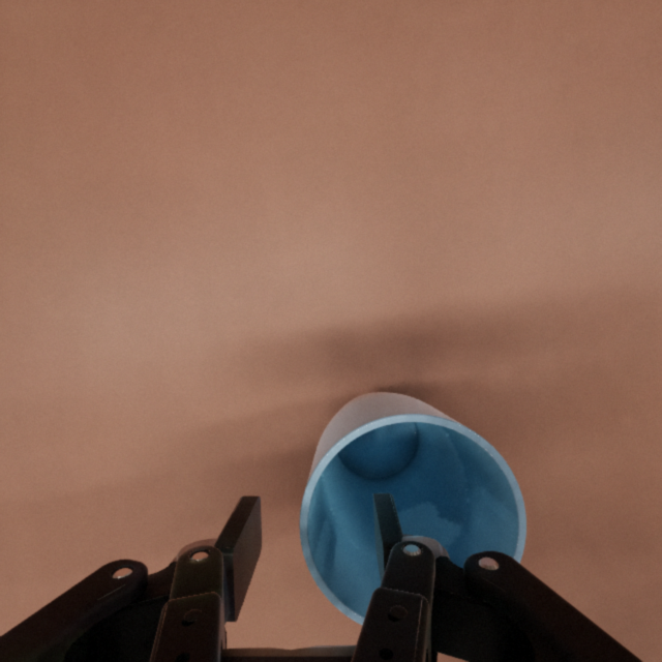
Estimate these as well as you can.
[INFO] nearest pick (the spot at (x=601, y=24), the spot at (x=457, y=597)): the spot at (x=457, y=597)
[INFO] the spot at (x=389, y=184) z-depth: 0.236 meters
[INFO] the spot at (x=461, y=68) camera distance: 0.235 meters
[INFO] viewer distance to the spot at (x=625, y=515): 0.244 meters
[INFO] the spot at (x=391, y=215) depth value: 0.237 meters
